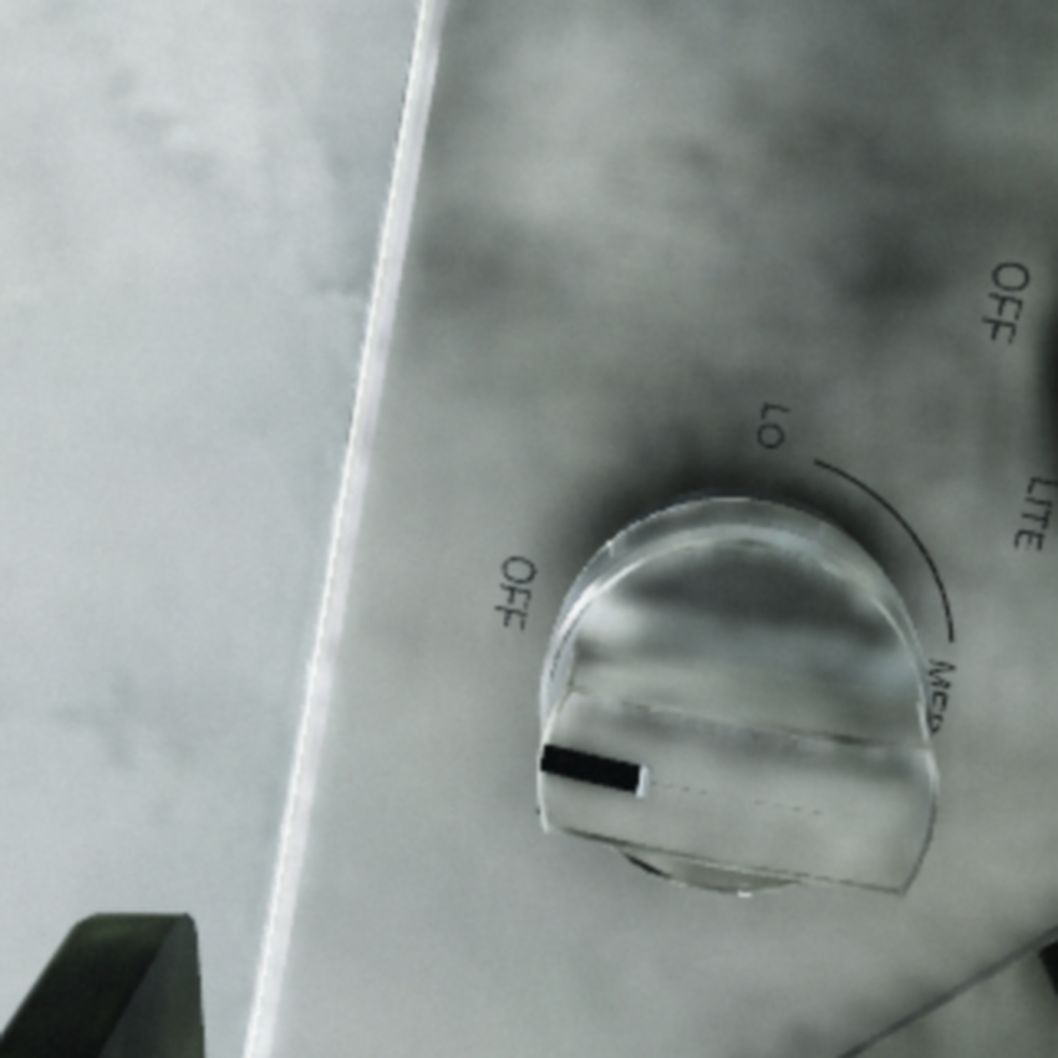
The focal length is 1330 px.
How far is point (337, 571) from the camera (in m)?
0.167
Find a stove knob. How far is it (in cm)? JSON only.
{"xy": [802, 759], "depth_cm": 12.4}
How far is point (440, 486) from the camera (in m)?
0.164
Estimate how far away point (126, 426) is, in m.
0.171
